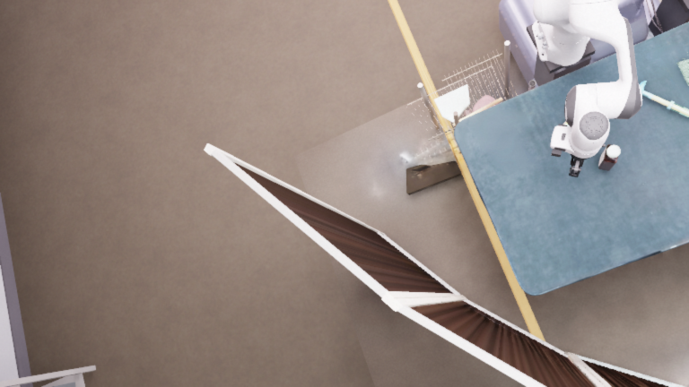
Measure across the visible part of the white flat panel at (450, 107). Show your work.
True size ≈ 13.9 cm
Opposite edges: (440, 112), (469, 98)
Size in pixels = √((469 - 440)² + (112 - 98)²) = 32 px
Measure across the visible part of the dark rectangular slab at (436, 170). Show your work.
True size ≈ 28.0 cm
Opposite edges: (406, 182), (457, 163)
Size in pixels = √((457 - 406)² + (182 - 163)²) = 54 px
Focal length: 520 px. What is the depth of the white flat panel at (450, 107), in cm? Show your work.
Distance from the camera = focal length × true size / size in pixels = 520 × 13.9 / 32 = 225.9 cm
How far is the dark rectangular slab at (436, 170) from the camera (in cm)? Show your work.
Distance from the camera = focal length × true size / size in pixels = 520 × 28.0 / 54 = 269.6 cm
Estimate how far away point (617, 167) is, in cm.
183.7
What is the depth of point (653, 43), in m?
1.878
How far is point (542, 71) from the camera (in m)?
2.120
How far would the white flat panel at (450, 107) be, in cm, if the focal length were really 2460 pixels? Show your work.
Distance from the camera = focal length × true size / size in pixels = 2460 × 13.9 / 32 = 1068.6 cm
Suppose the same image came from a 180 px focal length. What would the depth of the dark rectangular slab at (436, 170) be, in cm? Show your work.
Distance from the camera = focal length × true size / size in pixels = 180 × 28.0 / 54 = 93.3 cm
